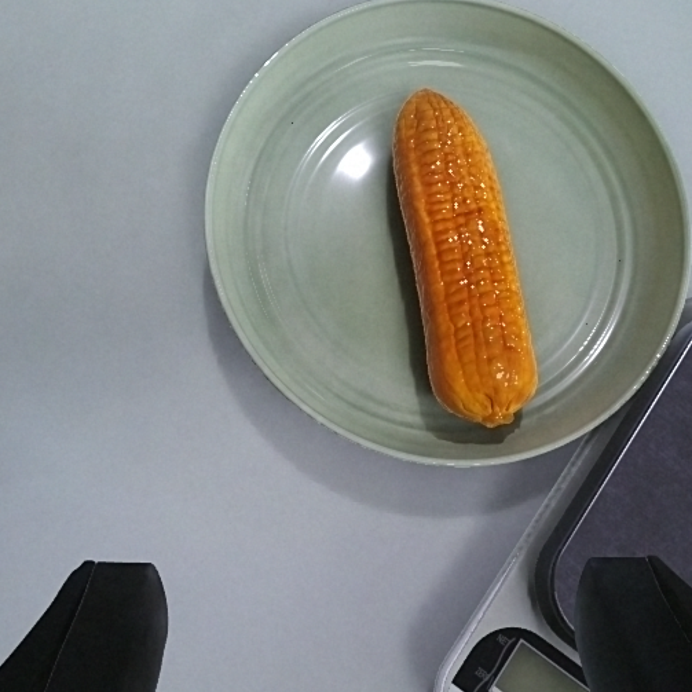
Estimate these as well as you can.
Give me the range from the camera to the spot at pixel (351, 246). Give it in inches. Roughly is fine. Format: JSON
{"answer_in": 12}

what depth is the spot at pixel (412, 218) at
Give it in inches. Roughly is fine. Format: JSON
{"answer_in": 11}

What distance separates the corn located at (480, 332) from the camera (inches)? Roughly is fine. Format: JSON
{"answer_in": 11}

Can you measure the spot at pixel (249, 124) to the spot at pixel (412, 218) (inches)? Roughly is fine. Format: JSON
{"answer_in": 3}

